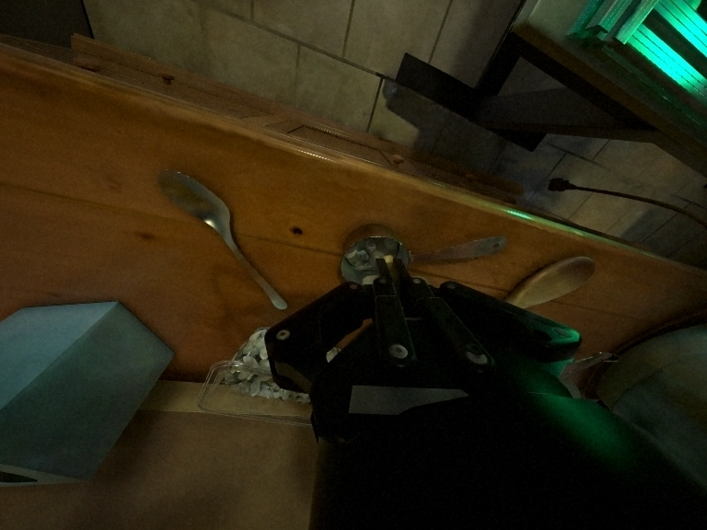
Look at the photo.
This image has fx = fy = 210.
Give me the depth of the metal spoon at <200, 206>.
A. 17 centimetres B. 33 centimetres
A
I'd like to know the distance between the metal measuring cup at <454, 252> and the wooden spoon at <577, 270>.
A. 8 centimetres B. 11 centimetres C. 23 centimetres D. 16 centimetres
D
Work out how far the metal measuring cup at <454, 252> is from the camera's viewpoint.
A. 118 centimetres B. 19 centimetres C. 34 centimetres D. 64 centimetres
B
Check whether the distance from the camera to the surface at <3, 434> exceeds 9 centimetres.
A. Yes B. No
A
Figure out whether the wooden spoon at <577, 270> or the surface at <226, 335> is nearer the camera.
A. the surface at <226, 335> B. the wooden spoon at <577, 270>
B
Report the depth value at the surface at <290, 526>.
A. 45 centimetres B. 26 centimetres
B
